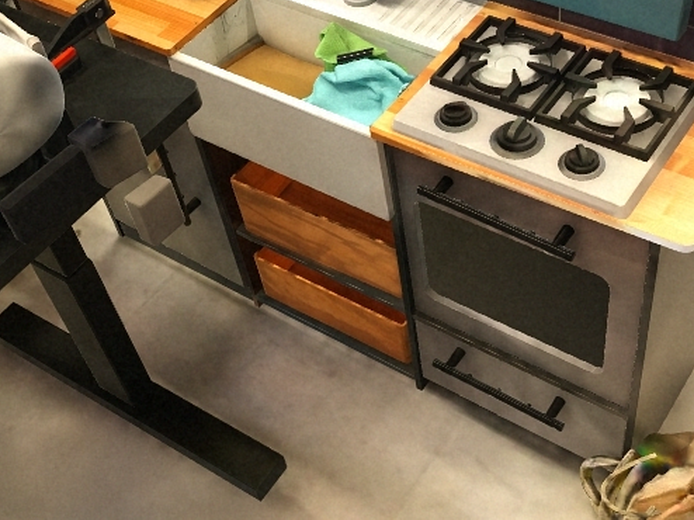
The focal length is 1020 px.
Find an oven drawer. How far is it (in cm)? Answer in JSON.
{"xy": [533, 394], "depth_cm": 143.6}
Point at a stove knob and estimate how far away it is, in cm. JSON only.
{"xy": [448, 114], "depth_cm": 116.2}
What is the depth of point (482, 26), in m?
1.265
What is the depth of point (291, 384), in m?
1.662
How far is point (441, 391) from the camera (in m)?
1.622
